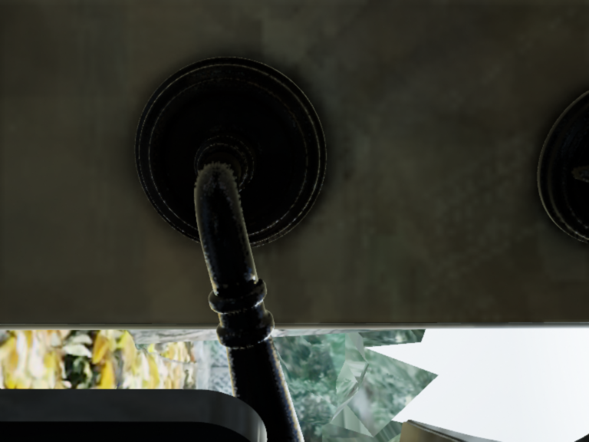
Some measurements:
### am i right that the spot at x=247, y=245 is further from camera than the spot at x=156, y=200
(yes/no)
no

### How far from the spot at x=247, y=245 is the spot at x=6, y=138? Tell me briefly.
Looks like 0.110 meters.

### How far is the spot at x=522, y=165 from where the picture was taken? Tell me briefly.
Its depth is about 0.193 meters.

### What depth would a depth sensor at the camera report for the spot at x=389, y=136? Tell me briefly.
It's roughly 0.190 meters from the lens.

